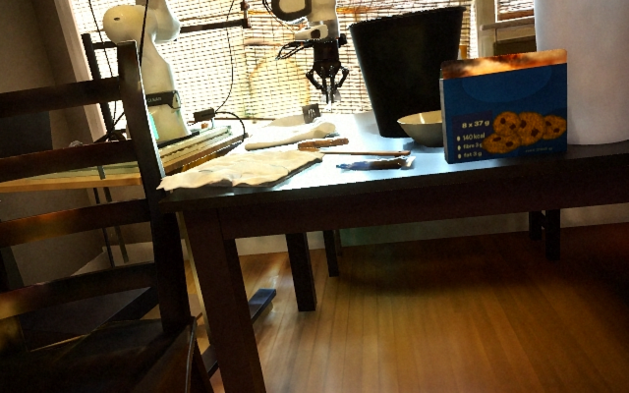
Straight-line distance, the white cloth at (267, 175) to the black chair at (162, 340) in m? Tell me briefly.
About 0.432 metres.
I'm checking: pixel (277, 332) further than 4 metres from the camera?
no
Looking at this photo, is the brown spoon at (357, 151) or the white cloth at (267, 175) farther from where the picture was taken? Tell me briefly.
My answer is the brown spoon.
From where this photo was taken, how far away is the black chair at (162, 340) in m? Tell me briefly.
0.958 metres from the camera.
